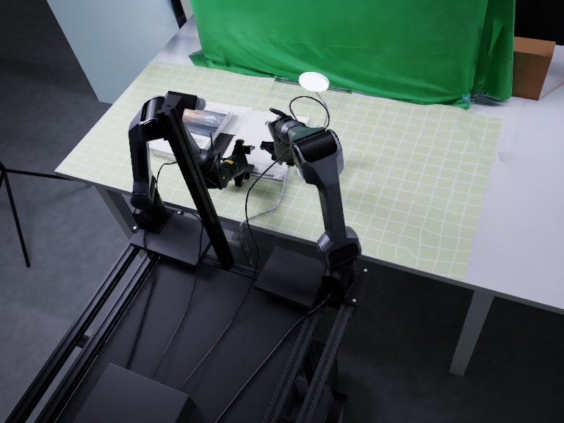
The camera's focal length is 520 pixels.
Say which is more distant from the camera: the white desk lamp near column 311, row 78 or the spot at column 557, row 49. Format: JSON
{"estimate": "spot at column 557, row 49"}
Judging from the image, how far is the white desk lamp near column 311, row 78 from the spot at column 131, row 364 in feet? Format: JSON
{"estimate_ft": 2.9}
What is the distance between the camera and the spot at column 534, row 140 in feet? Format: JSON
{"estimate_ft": 5.2}
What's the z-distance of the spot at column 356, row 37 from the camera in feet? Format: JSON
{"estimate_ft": 5.4}
